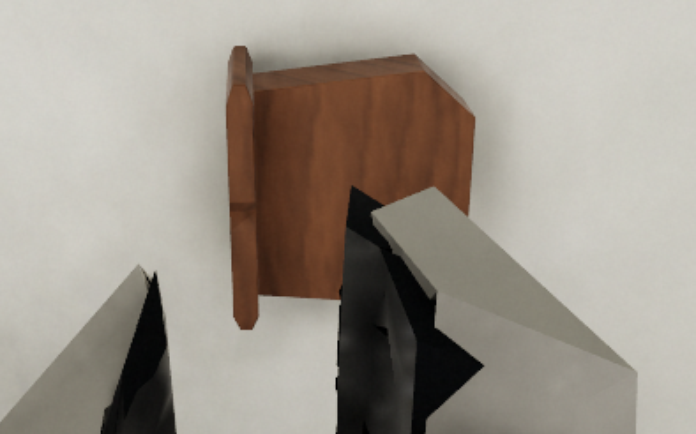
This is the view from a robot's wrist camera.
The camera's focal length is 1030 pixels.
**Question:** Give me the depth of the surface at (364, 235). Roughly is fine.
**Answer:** About 4 inches.

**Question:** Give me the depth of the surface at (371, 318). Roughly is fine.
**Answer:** About 4 inches.

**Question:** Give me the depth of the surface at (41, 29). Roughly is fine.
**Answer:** About 7 inches.

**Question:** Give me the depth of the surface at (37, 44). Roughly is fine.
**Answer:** About 7 inches.

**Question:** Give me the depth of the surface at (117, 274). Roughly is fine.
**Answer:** About 7 inches.

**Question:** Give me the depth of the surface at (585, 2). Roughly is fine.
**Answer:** About 6 inches.

